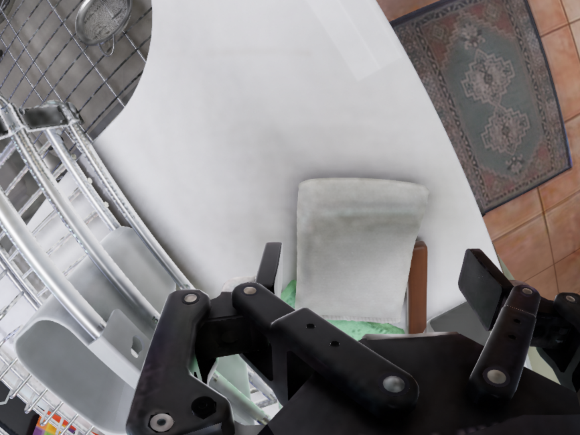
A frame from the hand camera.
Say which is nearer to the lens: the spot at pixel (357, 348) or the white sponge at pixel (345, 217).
the spot at pixel (357, 348)
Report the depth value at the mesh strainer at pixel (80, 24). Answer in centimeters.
~32.2cm
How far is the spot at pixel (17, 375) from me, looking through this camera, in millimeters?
~302mm
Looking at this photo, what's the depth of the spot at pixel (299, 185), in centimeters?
~19.9cm
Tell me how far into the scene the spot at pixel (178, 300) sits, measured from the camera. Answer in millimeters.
~105mm
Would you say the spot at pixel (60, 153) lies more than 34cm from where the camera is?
no
